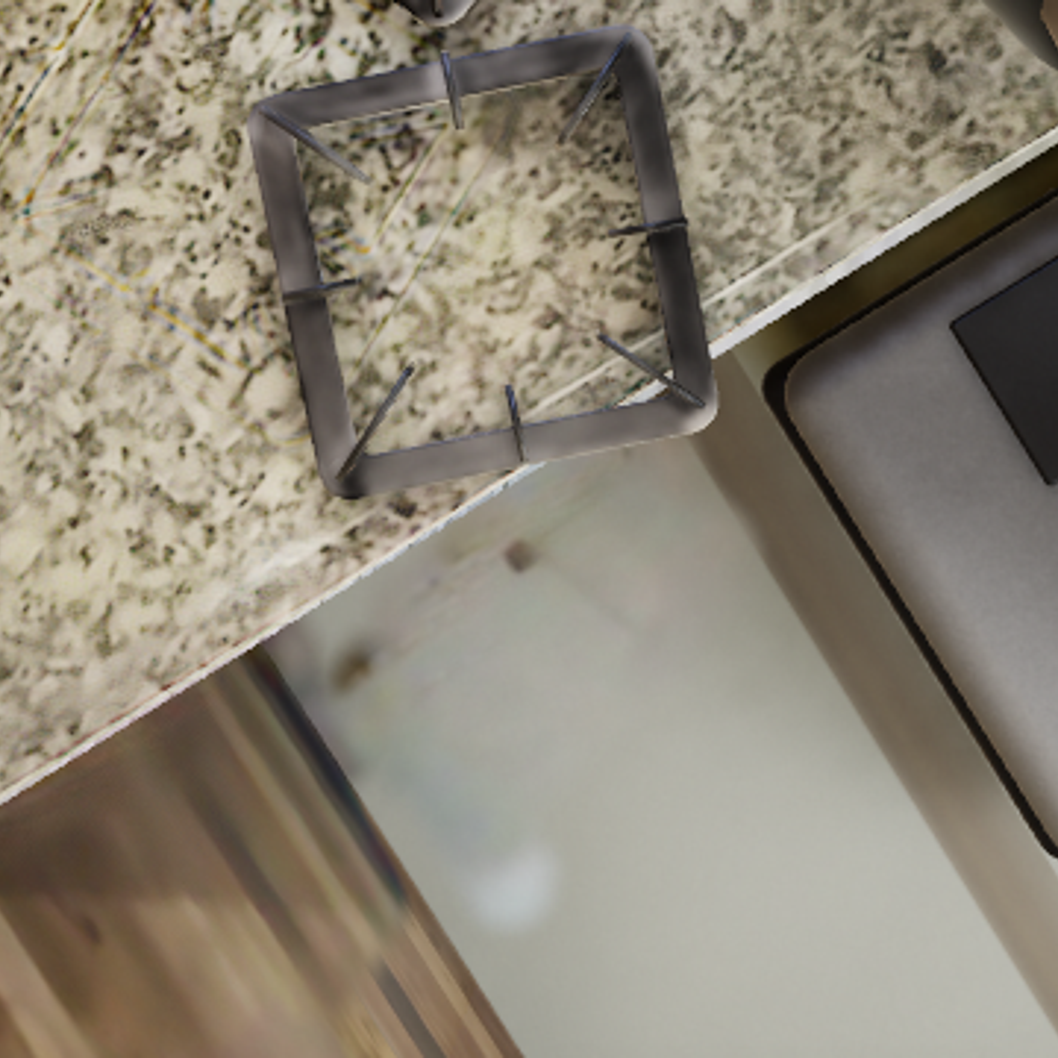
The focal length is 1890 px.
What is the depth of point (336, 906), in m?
1.459
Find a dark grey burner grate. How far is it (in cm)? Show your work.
Location: (689, 336)
Opposite edges: (443, 53), (525, 466)
Apparent span = sqrt((525 - 443)**2 + (466 - 53)**2) = 421 px
Physical span ~ 18.0 cm
Depth = focal length * physical span / apparent span = 1890 * 18.0 / 421 = 80.8 cm
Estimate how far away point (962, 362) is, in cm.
146.2
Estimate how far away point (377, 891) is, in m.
1.585
